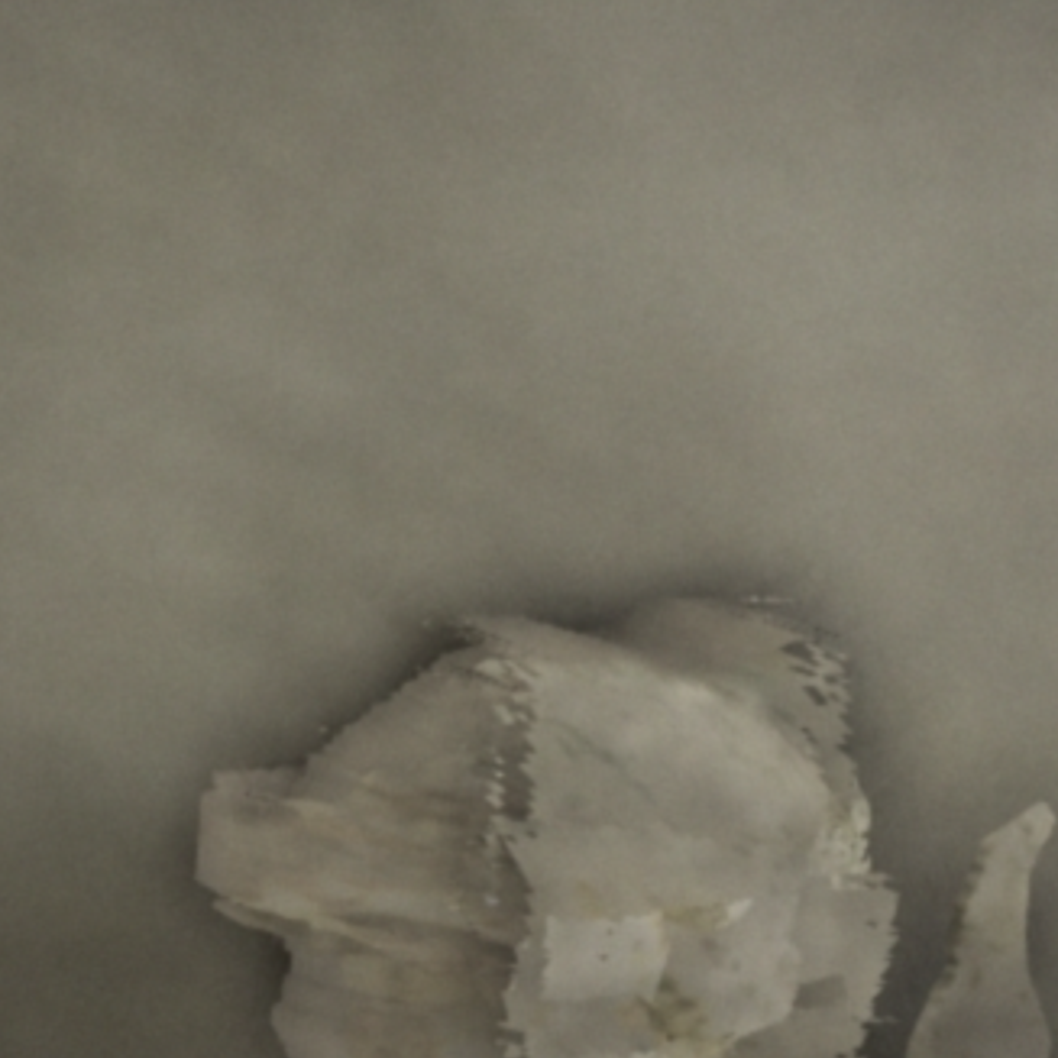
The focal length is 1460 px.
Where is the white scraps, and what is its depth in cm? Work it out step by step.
Location: (444, 904)
Edge pixels: (214, 902), (1028, 902)
Size in pixels = 1028 - 214 = 814 px
Real size ≈ 6.5 cm
Depth = focal length · real size / size in pixels = 1460 · 6.5 / 814 = 11.7 cm
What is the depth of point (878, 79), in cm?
11.5
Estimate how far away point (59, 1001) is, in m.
0.13
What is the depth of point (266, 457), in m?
0.12
